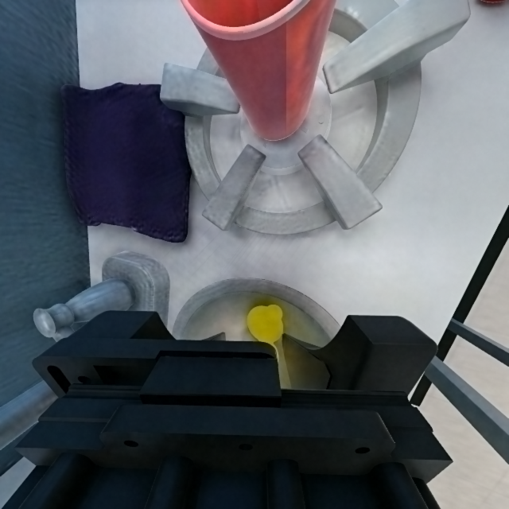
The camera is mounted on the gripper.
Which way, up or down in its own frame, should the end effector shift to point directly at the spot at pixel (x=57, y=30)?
up

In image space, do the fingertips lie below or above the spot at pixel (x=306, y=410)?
above

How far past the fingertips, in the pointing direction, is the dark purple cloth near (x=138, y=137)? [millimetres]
25

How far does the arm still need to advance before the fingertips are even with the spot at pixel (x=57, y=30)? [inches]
2.0

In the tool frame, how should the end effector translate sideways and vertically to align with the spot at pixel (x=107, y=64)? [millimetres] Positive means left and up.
(113, 224)

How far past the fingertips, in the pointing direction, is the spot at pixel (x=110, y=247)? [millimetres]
26

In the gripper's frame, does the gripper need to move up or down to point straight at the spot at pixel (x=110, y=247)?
up

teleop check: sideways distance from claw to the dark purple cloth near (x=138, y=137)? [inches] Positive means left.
3.3

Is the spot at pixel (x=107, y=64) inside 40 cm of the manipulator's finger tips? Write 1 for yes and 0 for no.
1

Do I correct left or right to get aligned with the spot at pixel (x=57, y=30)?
left

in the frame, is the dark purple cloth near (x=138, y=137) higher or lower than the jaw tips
higher

